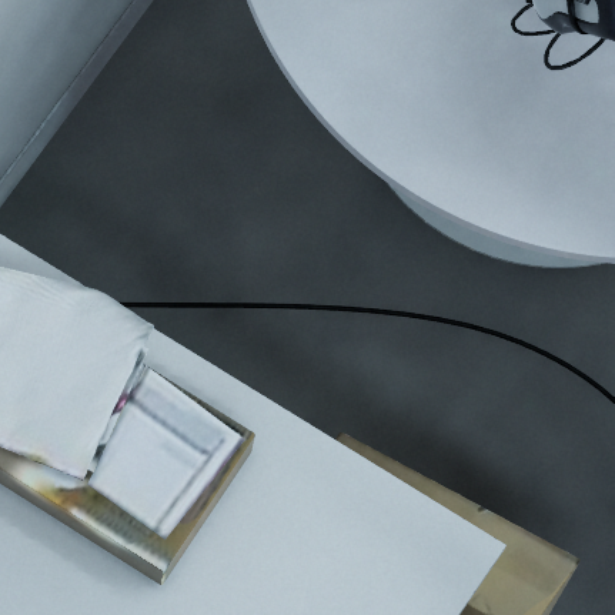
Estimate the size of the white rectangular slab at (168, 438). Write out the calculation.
Physical span ~ 14.0 cm
Edges: (118, 506), (196, 402)
Span in the image = sqrt((196 - 118)**2 + (506 - 402)**2) = 130 px
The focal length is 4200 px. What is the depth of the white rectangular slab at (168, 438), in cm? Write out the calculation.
Distance = focal length * physical span / span in the image = 4200 * 14.0 / 130 = 452.3 cm
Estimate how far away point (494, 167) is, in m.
4.675
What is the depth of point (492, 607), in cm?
481.9
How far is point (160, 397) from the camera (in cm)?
450.1
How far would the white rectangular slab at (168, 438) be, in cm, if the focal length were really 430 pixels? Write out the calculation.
Distance = focal length * physical span / span in the image = 430 * 14.0 / 130 = 46.3 cm
